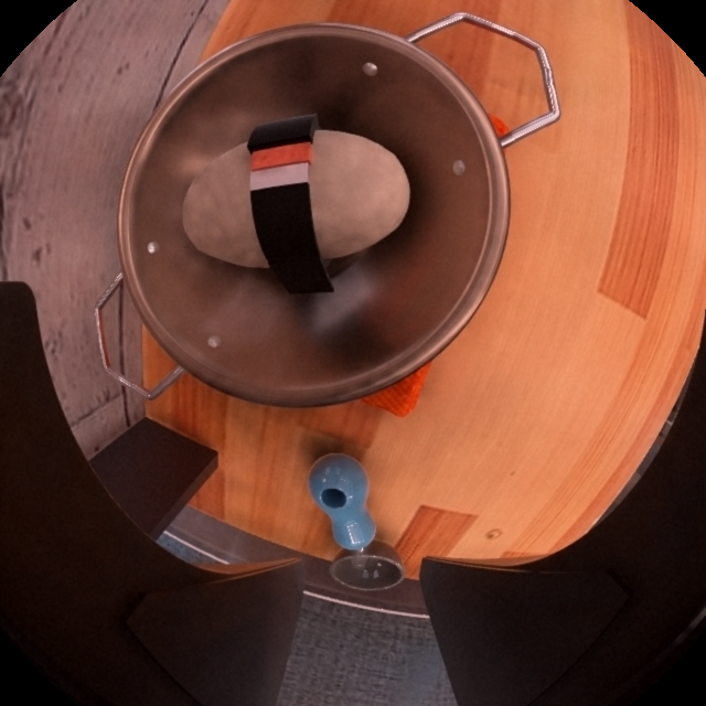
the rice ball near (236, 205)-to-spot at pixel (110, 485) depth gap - 3.1 centimeters.
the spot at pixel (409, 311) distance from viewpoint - 7.2 centimeters.
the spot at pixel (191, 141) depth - 6.7 centimeters.
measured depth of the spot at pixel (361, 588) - 12.7 centimeters.
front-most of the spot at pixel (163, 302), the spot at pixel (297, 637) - The spot at pixel (163, 302).
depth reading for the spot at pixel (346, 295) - 8.6 centimeters.
